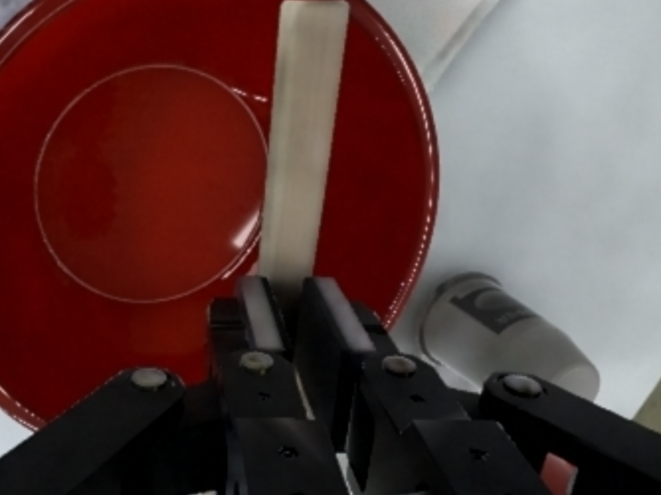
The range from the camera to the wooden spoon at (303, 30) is 15 cm.
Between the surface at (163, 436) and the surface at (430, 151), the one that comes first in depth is the surface at (163, 436).
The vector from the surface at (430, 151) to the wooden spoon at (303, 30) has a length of 12 cm.
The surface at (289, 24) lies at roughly 15 cm from the camera.
